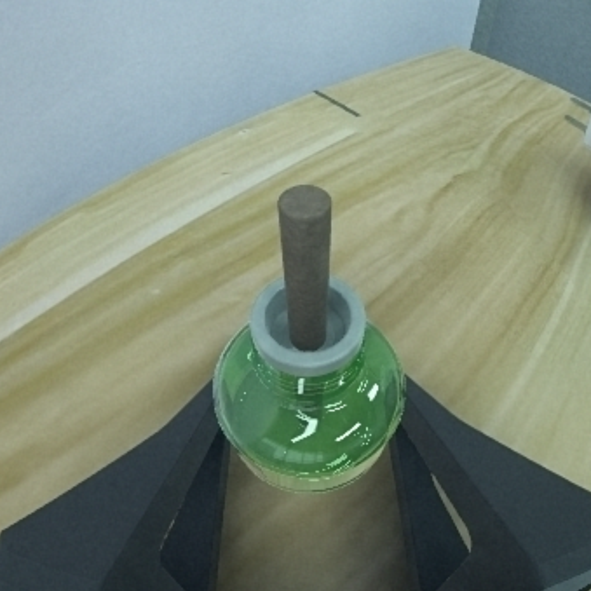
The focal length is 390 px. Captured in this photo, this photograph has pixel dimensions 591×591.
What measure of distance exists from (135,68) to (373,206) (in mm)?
155

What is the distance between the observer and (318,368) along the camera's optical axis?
6.5cm

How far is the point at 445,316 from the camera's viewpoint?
0.451 feet

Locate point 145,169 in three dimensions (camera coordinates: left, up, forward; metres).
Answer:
(0.082, 0.067, 0.195)

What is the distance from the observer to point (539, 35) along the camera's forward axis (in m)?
0.393

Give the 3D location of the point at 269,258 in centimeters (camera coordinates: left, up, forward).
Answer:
(1.0, 1.5, 15.5)

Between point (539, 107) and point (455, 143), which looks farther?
point (539, 107)

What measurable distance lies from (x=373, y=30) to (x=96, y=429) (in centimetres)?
38.2

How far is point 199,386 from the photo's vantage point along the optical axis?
0.123 meters

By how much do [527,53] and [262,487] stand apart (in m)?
0.623

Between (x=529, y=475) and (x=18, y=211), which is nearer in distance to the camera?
(x=529, y=475)

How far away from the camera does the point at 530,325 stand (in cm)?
13.3

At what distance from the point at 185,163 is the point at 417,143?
0.437ft

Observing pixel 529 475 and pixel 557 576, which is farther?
pixel 529 475

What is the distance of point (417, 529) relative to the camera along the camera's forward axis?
82 millimetres

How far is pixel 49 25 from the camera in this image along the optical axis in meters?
0.131

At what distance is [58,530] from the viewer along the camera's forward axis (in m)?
0.042
